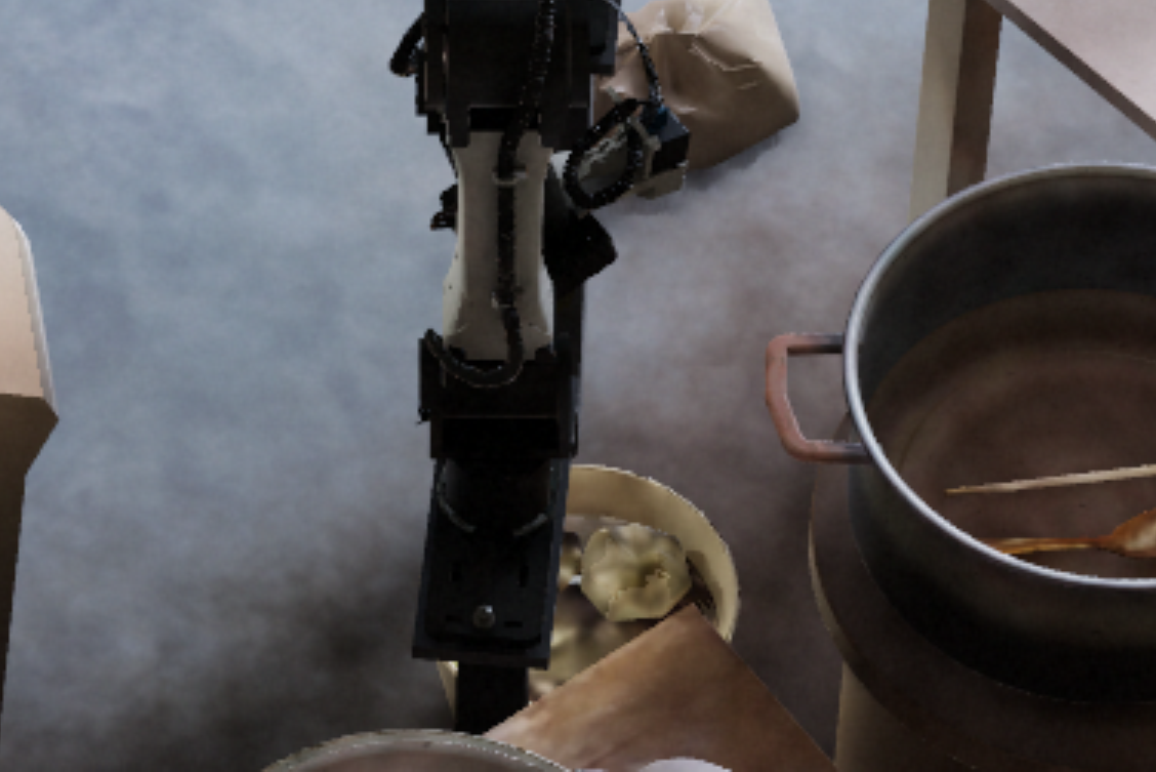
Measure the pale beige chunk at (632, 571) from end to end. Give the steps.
Actual span ≈ 7.2 cm
Edge pixels: (581, 576), (688, 566)
Span in the image = √((688 - 581)² + (576 - 566)²) = 107 px
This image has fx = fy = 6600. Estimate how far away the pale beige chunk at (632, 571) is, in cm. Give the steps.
Depth = focal length × actual span / span in the image = 6600 × 7.2 / 107 = 444.1 cm
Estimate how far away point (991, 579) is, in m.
3.803
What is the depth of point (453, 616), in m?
3.859
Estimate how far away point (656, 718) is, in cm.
381.9
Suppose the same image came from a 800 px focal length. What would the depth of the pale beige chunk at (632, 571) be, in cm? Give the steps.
Depth = focal length × actual span / span in the image = 800 × 7.2 / 107 = 53.8 cm
